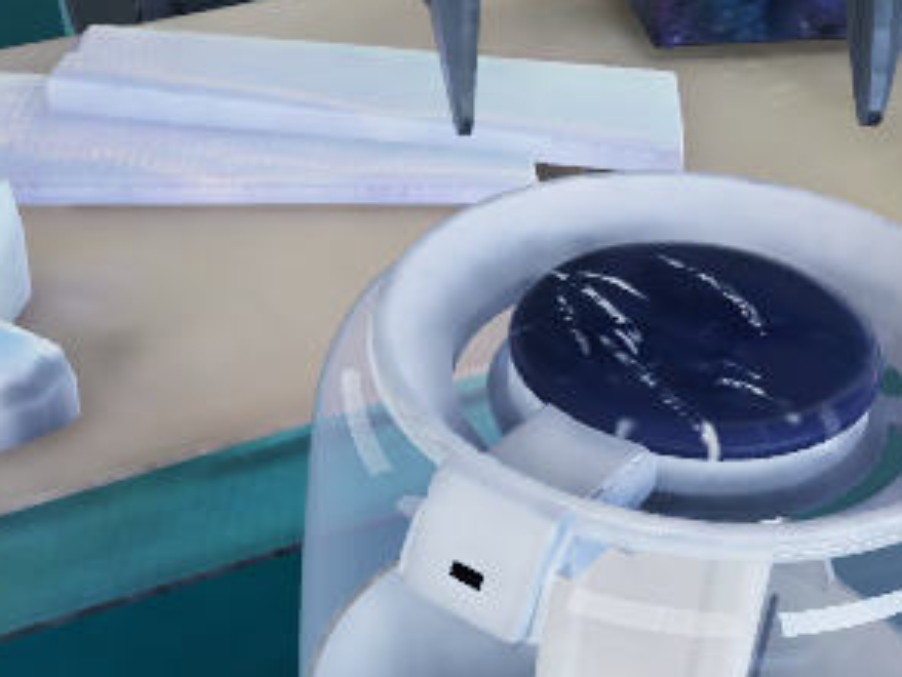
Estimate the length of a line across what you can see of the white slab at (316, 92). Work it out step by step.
True size ≈ 30.1 cm
Edge pixels: (56, 70), (680, 123)
Apparent size = √((680 − 56)² + (123 − 70)²) = 626 px
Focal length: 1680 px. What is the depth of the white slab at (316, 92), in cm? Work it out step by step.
Depth = focal length × true size / apparent size = 1680 × 30.1 / 626 = 80.8 cm
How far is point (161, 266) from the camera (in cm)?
73.0
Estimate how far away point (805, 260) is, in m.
0.383
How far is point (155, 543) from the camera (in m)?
0.597
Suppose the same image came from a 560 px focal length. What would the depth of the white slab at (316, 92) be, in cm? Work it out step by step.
Depth = focal length × true size / apparent size = 560 × 30.1 / 626 = 26.9 cm
